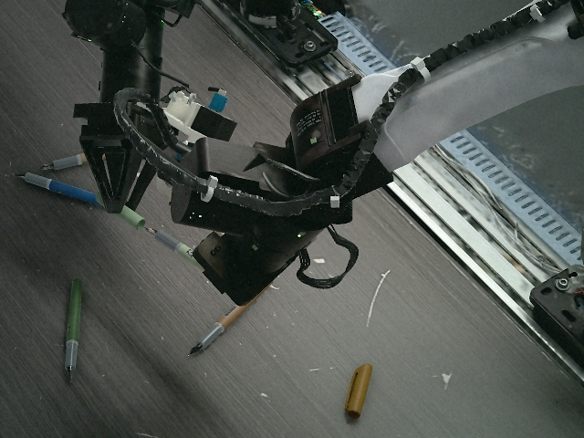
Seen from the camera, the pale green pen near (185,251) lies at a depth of 1.26 m.
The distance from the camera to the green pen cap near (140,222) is 1.30 m.
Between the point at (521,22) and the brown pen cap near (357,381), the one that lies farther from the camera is the brown pen cap near (357,381).
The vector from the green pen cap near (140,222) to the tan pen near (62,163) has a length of 0.21 m.
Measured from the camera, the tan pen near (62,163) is 1.46 m away.
